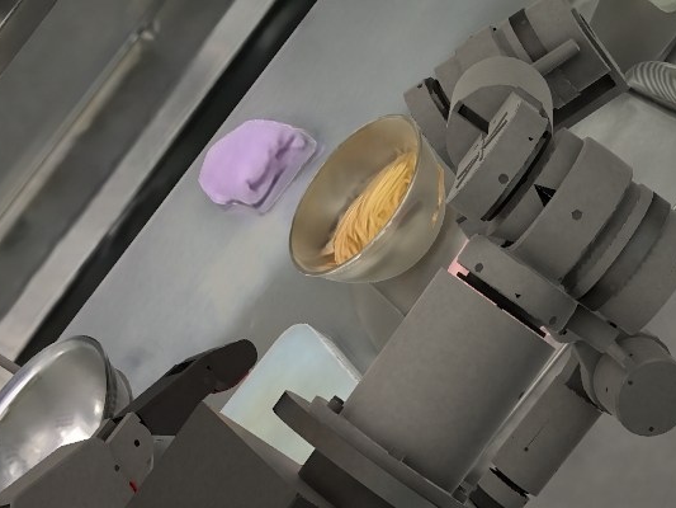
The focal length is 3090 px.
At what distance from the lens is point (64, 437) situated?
9.995 ft

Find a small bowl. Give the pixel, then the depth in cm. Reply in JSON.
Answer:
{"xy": [321, 200], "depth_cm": 289.7}

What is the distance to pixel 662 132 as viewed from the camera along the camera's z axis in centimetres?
263.7

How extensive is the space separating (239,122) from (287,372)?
1.626ft

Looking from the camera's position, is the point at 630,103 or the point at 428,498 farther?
the point at 630,103

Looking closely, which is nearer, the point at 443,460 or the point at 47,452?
the point at 443,460

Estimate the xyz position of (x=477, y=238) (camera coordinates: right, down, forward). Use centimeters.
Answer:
(9.1, -1.0, 202.4)

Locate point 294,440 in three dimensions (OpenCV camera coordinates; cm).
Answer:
(-3.9, 16.6, 275.9)

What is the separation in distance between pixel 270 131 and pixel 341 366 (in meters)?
0.424

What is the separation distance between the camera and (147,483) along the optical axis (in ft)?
6.792

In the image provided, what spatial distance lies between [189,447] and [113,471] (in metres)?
0.469

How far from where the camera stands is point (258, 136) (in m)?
3.132

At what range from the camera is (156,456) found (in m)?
3.008

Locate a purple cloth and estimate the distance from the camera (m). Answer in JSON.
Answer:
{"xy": [258, 184], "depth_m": 3.111}

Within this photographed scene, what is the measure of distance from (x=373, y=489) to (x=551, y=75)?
45.7cm

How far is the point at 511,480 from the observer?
247.8 cm

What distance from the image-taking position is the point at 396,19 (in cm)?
311.4

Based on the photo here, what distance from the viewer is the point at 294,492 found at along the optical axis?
1.922 metres
